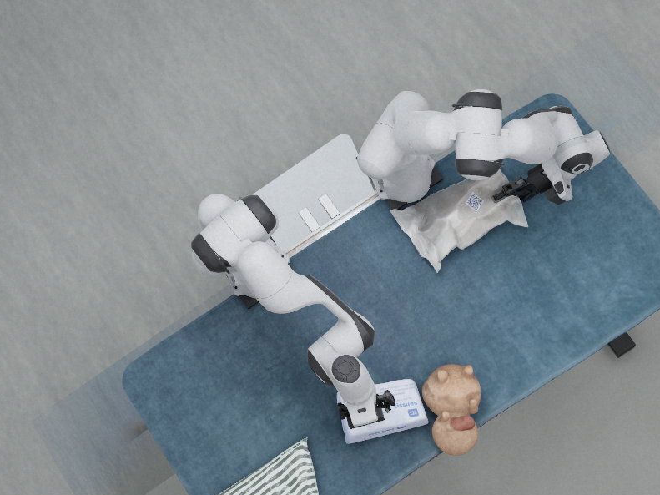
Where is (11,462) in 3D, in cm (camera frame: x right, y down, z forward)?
(-109.2, 73.8, 459.9)

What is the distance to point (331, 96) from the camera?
4.822 metres

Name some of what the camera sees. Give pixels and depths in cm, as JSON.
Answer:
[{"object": "tan plush toy", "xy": [450, 388], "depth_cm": 355.3}, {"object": "off-white bag", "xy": [445, 216], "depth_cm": 376.1}]

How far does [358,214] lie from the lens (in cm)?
387.6

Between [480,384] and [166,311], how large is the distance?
1.411 m

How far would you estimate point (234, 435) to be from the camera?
12.253ft

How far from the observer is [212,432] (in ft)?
12.295

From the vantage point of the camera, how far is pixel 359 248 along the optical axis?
12.607 ft

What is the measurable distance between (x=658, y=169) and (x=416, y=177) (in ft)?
3.839

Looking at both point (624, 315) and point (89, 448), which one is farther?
point (89, 448)

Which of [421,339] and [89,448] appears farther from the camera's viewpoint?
[89,448]

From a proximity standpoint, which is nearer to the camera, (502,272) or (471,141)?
(471,141)

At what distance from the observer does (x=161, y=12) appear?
5.043 m

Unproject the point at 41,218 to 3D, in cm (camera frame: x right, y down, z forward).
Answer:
(-104.3, -10.6, 486.4)

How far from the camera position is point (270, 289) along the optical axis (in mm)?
3154

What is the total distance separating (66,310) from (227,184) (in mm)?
719

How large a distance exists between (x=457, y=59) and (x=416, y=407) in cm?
163.5

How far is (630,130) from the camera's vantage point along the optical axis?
460.0cm
